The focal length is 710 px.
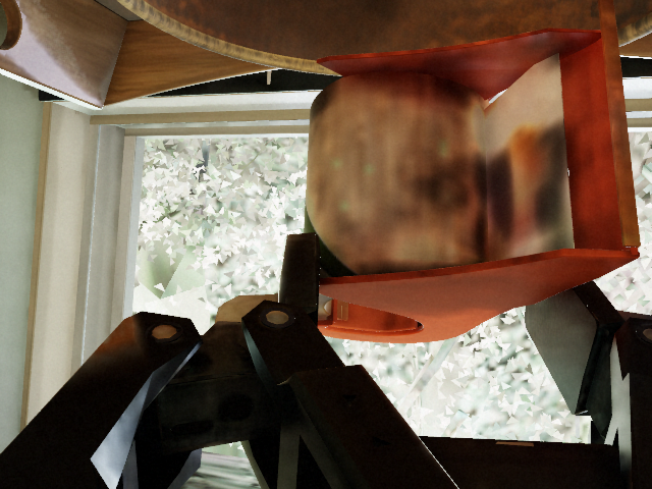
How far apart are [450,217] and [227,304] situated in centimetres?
5.7

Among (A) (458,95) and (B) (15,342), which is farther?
(B) (15,342)

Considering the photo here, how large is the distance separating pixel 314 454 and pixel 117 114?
703 mm

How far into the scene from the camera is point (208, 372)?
0.380 ft

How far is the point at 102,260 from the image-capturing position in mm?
782

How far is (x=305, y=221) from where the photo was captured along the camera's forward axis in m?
0.181

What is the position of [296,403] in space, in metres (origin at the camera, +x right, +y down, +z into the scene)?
(-0.004, 0.022, 0.097)

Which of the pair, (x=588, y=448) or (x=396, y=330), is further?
(x=396, y=330)

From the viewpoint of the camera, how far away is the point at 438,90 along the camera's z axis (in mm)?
173

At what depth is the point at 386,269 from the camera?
0.157 meters

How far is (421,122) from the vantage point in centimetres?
16.9

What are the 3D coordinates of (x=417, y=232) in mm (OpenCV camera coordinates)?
(20, -3, 159)

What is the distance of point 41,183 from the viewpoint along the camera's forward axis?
27.49 inches

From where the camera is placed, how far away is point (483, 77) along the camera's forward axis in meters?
0.172

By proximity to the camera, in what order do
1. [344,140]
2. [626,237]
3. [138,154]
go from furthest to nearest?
[138,154] → [344,140] → [626,237]

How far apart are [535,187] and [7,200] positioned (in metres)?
0.615

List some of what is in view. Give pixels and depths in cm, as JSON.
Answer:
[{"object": "red container", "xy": [429, 247], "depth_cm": 15.8}]

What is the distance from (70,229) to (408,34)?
460 mm
